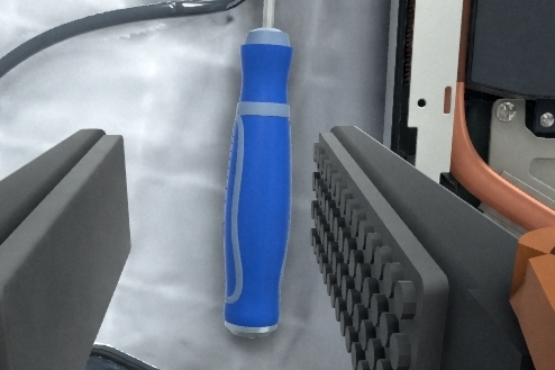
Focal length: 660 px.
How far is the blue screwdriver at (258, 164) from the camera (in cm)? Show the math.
True span ~ 2.0 cm
Opposite edges: (228, 163), (292, 167)
Span in the image = sqrt((292 - 228)**2 + (167 - 163)**2) = 64 px
Depth = focal length * true span / span in the image = 660 * 2.0 / 64 = 20.6 cm
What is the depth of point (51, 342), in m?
0.064
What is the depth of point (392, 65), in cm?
20.0
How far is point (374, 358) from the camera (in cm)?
6.3
